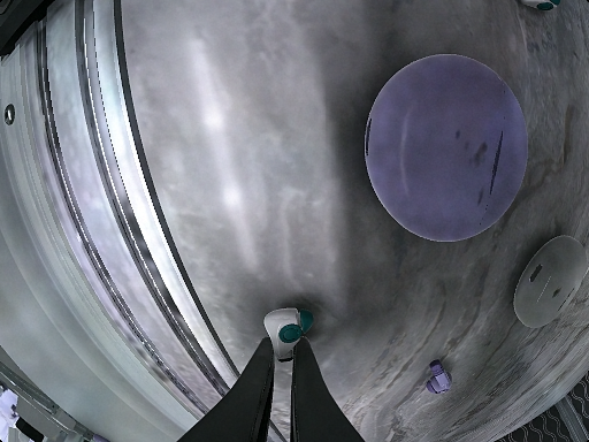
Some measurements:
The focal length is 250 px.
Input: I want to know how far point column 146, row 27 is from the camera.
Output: 5.1 centimeters
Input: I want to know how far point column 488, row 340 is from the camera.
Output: 10.4 centimeters
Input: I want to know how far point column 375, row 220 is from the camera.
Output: 7.6 centimeters
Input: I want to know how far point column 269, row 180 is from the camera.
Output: 7.2 centimeters
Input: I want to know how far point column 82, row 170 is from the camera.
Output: 7.0 centimeters
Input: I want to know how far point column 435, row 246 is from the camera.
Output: 7.9 centimeters
